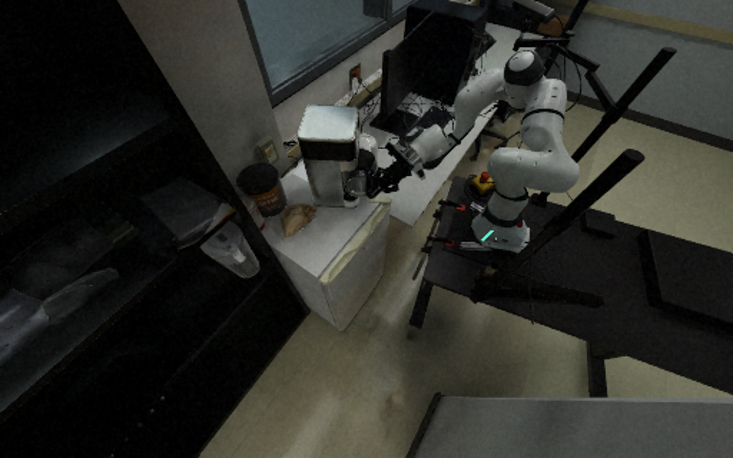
**How far off is the white cabinet at (345, 272) from whoever took this picture?
A. 2211 millimetres B. 1100 millimetres C. 548 millimetres**
B. 1100 millimetres

**Taking depth into account, what's the distance between the glass coffee pot at (367, 169) and the coffee tub at (265, 205)?
A. 250 millimetres B. 437 millimetres**
B. 437 millimetres

**I'd like to know which is nearer the camera: point (232, 16) or the black computer monitor at (398, 62).
A. the black computer monitor at (398, 62) B. point (232, 16)**
B. point (232, 16)

**Which of the glass coffee pot at (367, 169) or point (36, 158) is the shorter distance from the camera?
A. point (36, 158) B. the glass coffee pot at (367, 169)**
A. point (36, 158)

**Next: the coffee tub at (265, 205) or point (23, 57), which is closer to the camera?
A. the coffee tub at (265, 205) B. point (23, 57)**
B. point (23, 57)

